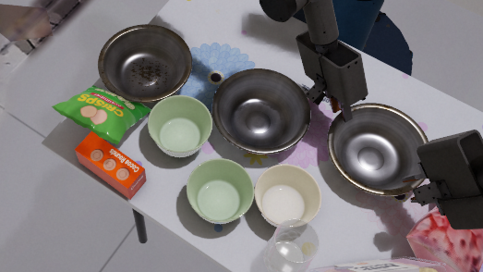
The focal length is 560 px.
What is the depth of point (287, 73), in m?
1.150
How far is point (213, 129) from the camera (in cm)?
108.6
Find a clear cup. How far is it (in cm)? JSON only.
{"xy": [285, 242], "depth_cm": 95.9}
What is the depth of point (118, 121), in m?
0.968
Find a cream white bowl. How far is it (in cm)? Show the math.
Position in the image: (290, 193)
Edges: (254, 198), (320, 190)
Apparent size = sqrt((320 - 254)^2 + (198 - 190)^2) = 66 px
Actual size ≈ 11.3 cm
Depth = focal length * actual size / apparent size = 560 * 11.3 / 66 = 95.9 cm
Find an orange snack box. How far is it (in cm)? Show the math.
Position in the image: (133, 179)
Edges: (80, 142), (141, 186)
Apparent size = sqrt((141 - 80)^2 + (186 - 142)^2) = 75 px
Actual size ≈ 13.6 cm
Depth = focal length * actual size / apparent size = 560 * 13.6 / 75 = 101.5 cm
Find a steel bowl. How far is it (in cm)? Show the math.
Position in the image: (130, 62)
Edges: (98, 63), (192, 63)
Apparent size = 192 - 98 = 94 px
Actual size ≈ 18.7 cm
Depth = focal length * actual size / apparent size = 560 * 18.7 / 94 = 111.4 cm
